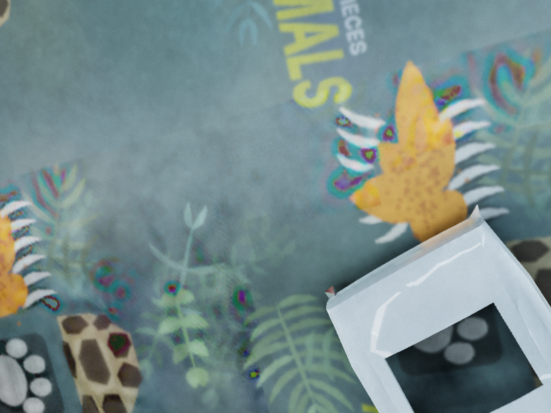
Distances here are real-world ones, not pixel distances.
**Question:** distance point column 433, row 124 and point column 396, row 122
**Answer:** 0.4in

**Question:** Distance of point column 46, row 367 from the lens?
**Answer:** 7.6in

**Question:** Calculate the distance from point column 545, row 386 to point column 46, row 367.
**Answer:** 6.0in

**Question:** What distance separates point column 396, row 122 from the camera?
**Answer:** 6.1in

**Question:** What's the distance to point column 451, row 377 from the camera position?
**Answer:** 6.4in

